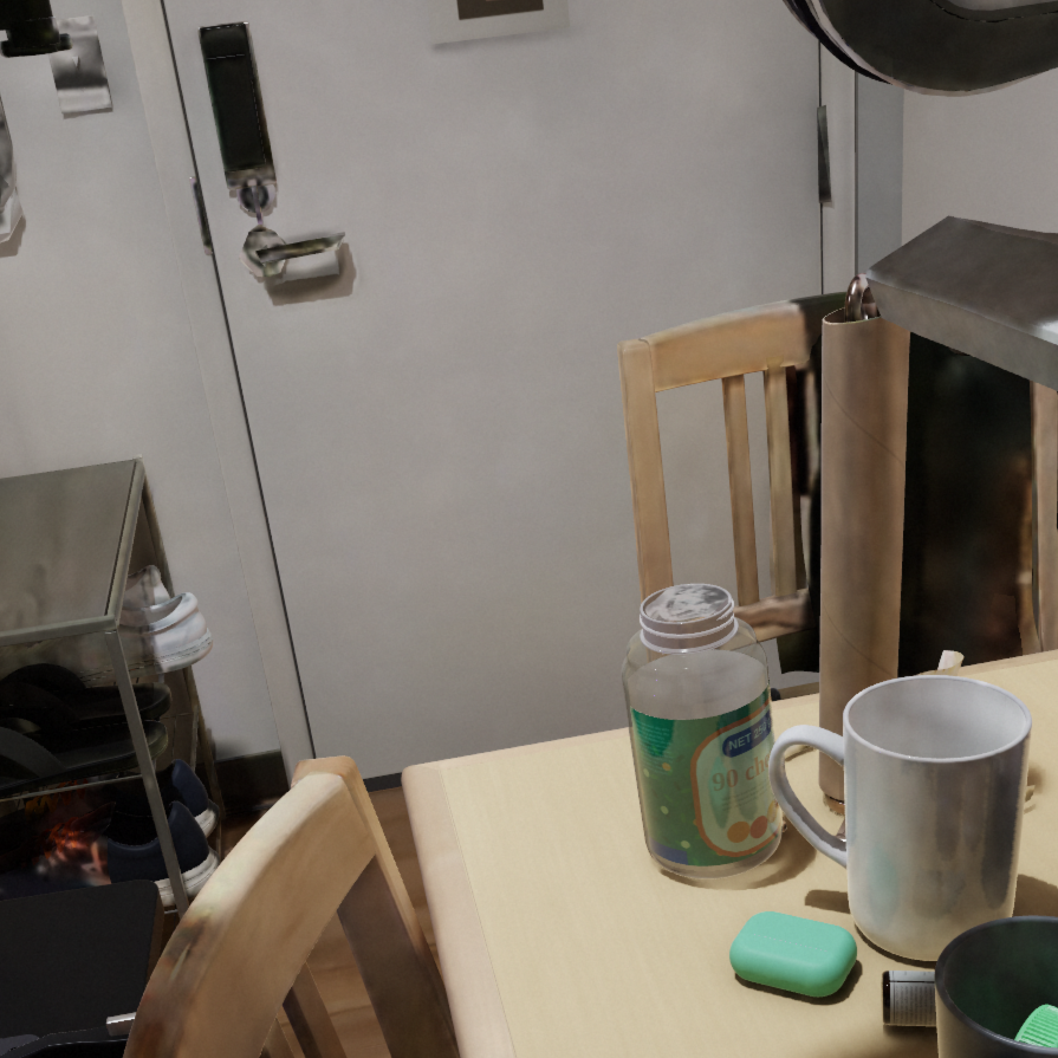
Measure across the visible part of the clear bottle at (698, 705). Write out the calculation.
Actual size: about 16.3 cm
Endpoints: (682, 585), (723, 878)
Size in pixels = sqrt((723 - 682)^2 + (878 - 585)^2) = 296 px
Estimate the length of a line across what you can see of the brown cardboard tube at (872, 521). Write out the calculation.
Actual size: about 4.3 cm
Endpoints: (821, 521), (902, 522)
Size in pixels = sqrt((902 - 821)^2 + (522 - 521)^2) = 81 px
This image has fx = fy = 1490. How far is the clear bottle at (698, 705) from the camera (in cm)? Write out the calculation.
Distance from the camera = focal length * actual size / size in pixels = 1490 * 16.3 / 296 = 82.1 cm
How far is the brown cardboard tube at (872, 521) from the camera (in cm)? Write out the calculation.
Distance from the camera = focal length * actual size / size in pixels = 1490 * 4.3 / 81 = 79.1 cm
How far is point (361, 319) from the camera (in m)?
2.17
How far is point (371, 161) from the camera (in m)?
2.08
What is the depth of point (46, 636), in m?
1.66
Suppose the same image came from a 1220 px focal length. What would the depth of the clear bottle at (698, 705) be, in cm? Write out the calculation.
Distance from the camera = focal length * actual size / size in pixels = 1220 * 16.3 / 296 = 67.2 cm
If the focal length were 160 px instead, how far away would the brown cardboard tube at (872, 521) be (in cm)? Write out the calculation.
Distance from the camera = focal length * actual size / size in pixels = 160 * 4.3 / 81 = 8.5 cm
